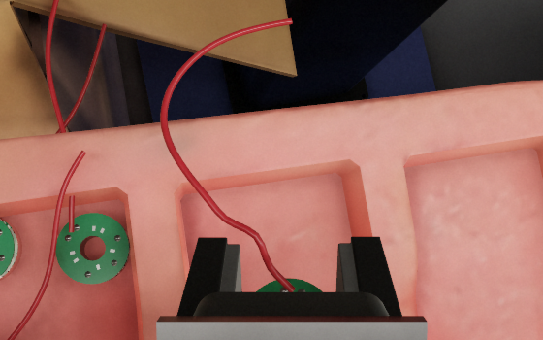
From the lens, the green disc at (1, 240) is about 21cm away.
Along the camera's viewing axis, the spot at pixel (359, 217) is 23cm out.
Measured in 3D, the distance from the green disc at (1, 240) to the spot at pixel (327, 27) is 45cm.
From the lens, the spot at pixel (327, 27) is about 62cm away.
